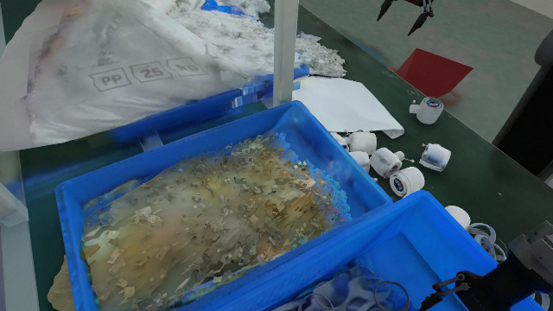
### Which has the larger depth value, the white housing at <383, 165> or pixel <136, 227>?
the white housing at <383, 165>

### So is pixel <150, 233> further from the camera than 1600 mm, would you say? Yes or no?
no

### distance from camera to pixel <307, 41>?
around 1137 mm

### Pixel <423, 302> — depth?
around 540 mm

